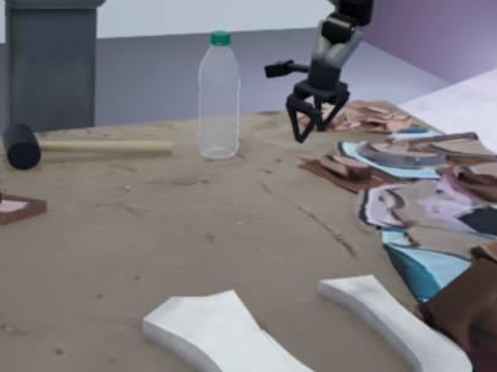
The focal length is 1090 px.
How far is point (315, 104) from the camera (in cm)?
202.7
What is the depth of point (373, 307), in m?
1.452
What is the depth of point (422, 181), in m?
1.901
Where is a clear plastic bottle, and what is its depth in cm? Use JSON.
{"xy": [214, 125], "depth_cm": 196.9}
